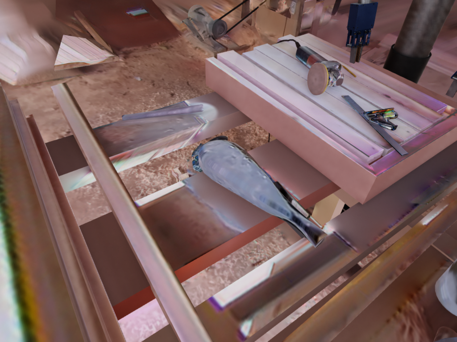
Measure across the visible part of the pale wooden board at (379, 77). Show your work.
Actual size ≈ 65.2 cm
Edges: (298, 36), (444, 110)
Apparent size = √((444 − 298)² + (110 − 36)²) = 164 px
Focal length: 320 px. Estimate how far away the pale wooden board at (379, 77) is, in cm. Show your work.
Distance from the camera = focal length × actual size ÷ apparent size = 320 × 65.2 ÷ 164 = 127.2 cm
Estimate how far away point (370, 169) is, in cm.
81.1
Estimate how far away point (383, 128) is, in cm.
94.9
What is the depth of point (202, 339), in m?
0.581
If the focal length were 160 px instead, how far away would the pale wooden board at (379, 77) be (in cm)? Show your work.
Distance from the camera = focal length × actual size ÷ apparent size = 160 × 65.2 ÷ 164 = 63.6 cm
